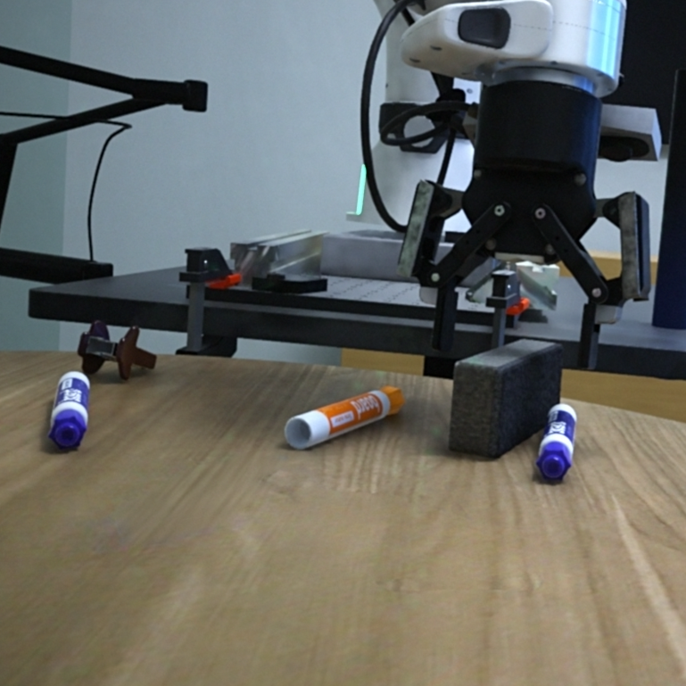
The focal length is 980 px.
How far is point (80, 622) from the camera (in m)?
0.304
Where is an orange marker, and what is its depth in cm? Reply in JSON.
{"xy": [378, 404], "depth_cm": 59.4}
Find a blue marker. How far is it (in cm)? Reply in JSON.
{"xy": [74, 400], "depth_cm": 52.2}
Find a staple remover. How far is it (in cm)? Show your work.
Position in the image: (126, 351)
Edges: (78, 344), (156, 358)
Size in pixels = sqrt((156 - 78)^2 + (358 - 344)^2) = 79 px
Actual size ≈ 5.6 cm
Depth = focal length * actual size / size in pixels = 980 * 5.6 / 79 = 69.5 cm
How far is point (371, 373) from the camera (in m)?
0.763
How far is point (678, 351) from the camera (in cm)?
81.0
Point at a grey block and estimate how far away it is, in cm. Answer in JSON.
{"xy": [487, 399], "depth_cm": 53.2}
